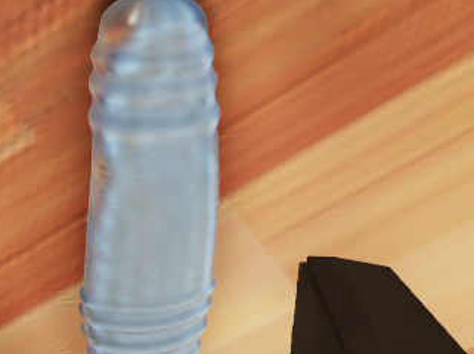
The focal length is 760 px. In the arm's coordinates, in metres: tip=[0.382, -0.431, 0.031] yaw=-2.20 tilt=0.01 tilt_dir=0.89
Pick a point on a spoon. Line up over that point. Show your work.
Spoon: at (169, 186)
Where the gripper would land: (126, 219)
Gap right in the picture ≈ 0.007 m
Gap up in the picture ≈ 0.006 m
Picture right, in the arm's axes = (cos(yaw), sin(yaw)) = (cos(-2.20), sin(-2.20)) = (-0.589, -0.808)
Picture up, in the arm's axes = (-sin(yaw), cos(yaw)) = (0.808, -0.589)
Move = gap right × picture right + gap up × picture up = 0.007 × (-0.589, -0.808) + 0.006 × (0.808, -0.589) = (0.001, -0.009) m
Goal = tip + move = (0.382, -0.431) + (0.001, -0.009) = (0.383, -0.440) m
Length of the move = √(0.001² + (-0.009)²) = 0.009 m
Lined up before the move (within 0.02 m)? 0.009 < 0.02, so yes
